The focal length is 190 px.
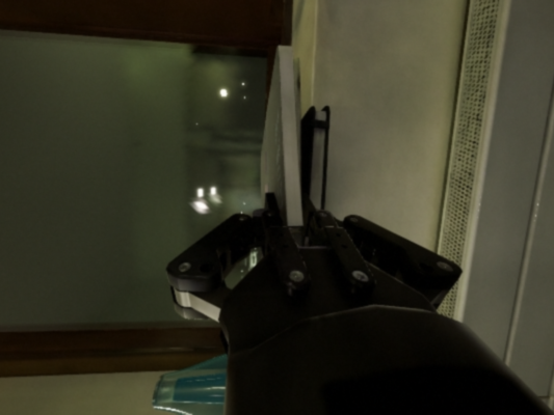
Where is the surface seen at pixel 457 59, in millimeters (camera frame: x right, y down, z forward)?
(220, -184, 265)

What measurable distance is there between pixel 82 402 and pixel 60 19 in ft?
2.374

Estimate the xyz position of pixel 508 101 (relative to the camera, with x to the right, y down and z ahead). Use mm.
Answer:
(239, -112, 229)

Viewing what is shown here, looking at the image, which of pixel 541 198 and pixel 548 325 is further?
pixel 548 325

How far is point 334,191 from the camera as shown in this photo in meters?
0.262

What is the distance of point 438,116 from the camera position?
270 millimetres

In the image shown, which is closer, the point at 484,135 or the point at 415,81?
the point at 484,135

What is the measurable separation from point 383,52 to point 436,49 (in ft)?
0.220

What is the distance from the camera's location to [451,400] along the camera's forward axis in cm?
3.1

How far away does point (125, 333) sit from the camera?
42.7cm

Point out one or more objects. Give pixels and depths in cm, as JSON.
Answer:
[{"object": "book", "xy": [289, 170], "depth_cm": 12.5}]

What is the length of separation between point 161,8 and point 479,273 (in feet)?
2.018

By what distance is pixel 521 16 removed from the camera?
221 mm

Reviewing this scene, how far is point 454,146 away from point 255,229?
29.0 centimetres

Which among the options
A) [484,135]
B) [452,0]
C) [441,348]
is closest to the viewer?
[441,348]

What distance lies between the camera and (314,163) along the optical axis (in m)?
0.188

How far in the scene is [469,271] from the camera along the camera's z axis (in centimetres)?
24.7

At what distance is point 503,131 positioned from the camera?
9.16 inches
